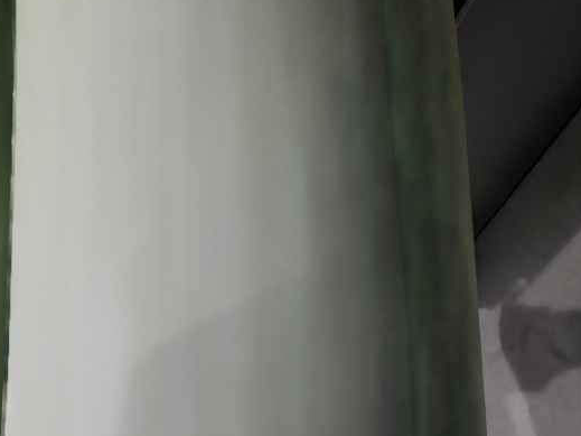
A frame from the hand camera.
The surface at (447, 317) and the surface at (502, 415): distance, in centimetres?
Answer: 74.9 cm
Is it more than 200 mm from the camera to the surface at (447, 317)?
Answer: no
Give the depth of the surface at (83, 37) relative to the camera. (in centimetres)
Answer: 6.4 cm
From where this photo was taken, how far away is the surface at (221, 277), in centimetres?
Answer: 5.5 cm
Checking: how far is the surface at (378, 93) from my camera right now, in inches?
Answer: 2.5 in
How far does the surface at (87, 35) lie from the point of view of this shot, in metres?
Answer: 0.064 m
